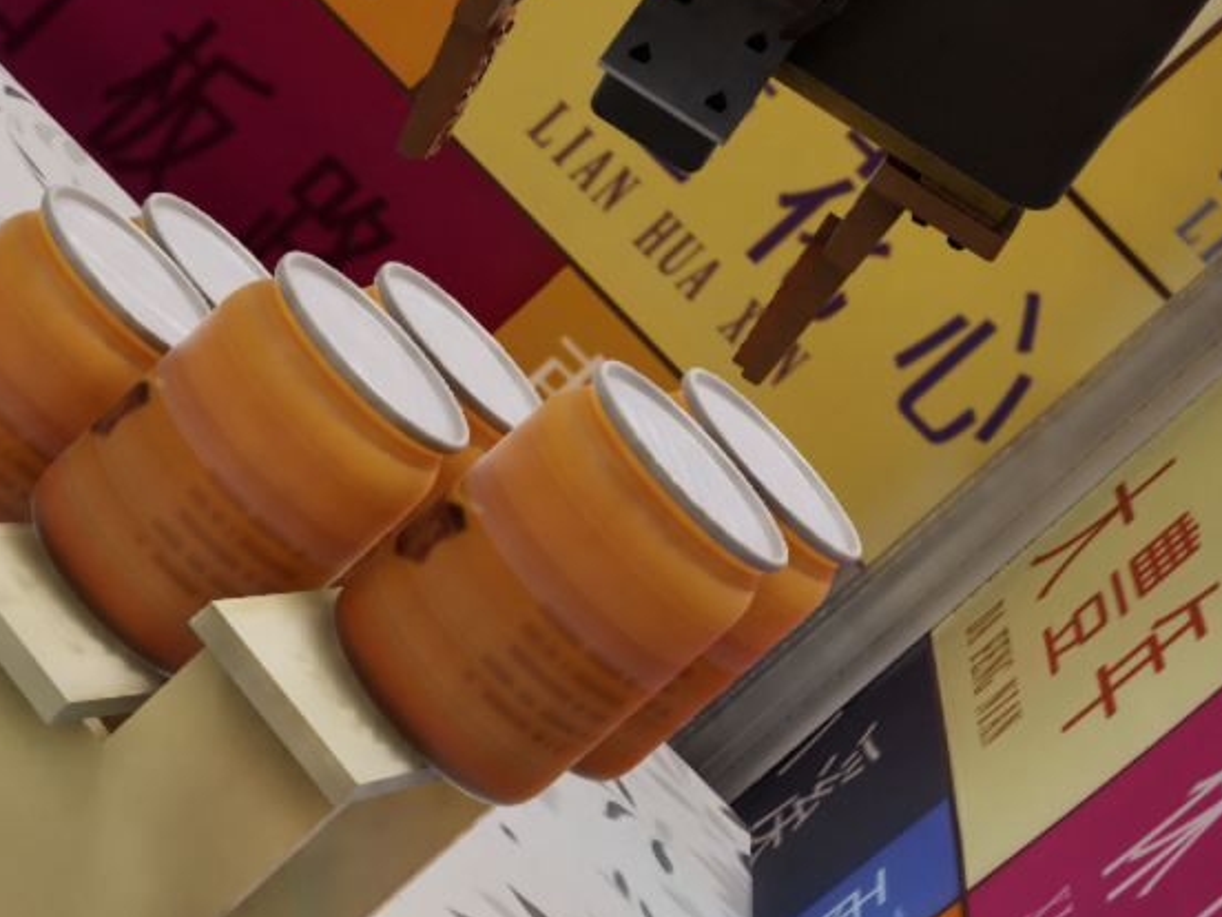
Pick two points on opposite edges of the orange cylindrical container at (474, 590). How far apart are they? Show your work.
Actual span ≈ 6.5 cm
Edges: (460, 478), (650, 696)
Span in pixels = √((650 − 460)² + (696 − 478)²) = 289 px
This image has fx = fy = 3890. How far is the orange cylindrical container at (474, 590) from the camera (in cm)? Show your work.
Distance = focal length × actual span / span in pixels = 3890 × 6.5 / 289 = 87.5 cm
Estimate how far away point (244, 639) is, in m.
0.84
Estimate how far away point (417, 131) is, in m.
0.78
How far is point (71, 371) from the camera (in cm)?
92.7
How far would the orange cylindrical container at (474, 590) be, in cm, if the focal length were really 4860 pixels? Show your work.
Distance = focal length × actual span / span in pixels = 4860 × 6.5 / 289 = 109.3 cm
